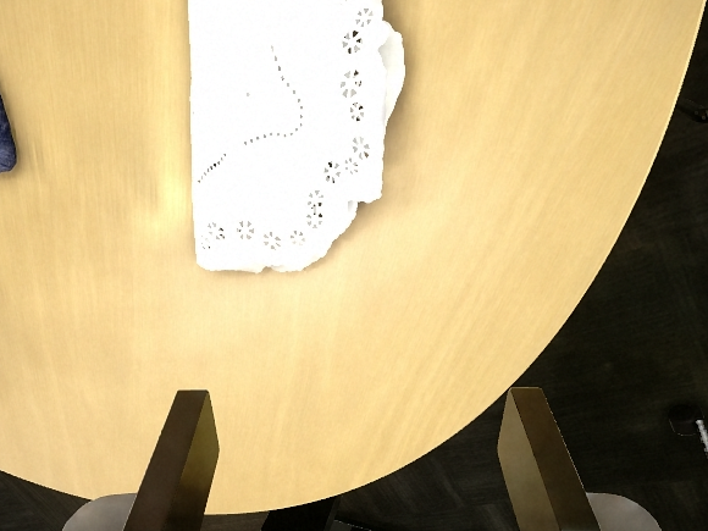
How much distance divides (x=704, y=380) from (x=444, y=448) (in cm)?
60.8

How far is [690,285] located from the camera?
101.7 cm

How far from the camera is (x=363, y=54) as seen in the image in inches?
9.88

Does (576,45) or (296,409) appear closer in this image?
(576,45)

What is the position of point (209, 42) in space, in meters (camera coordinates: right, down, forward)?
(-0.073, -0.113, 0.281)

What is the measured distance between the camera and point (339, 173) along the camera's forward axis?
0.299m

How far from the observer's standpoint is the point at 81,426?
0.506 metres

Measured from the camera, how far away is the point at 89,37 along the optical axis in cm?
30.7

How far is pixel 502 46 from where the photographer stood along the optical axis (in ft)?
0.832

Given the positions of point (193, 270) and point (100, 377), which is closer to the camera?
point (193, 270)

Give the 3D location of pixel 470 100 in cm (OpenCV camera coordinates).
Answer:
(5.7, -8.0, 26.9)

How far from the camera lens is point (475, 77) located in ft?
0.863

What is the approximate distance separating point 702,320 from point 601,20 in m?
1.000

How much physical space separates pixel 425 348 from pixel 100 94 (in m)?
0.249

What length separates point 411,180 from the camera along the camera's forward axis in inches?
11.71

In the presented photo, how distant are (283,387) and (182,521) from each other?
1.003 feet

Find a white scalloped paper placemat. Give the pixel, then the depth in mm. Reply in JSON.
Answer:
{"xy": [274, 126], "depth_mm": 292}

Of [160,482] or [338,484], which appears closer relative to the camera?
[160,482]
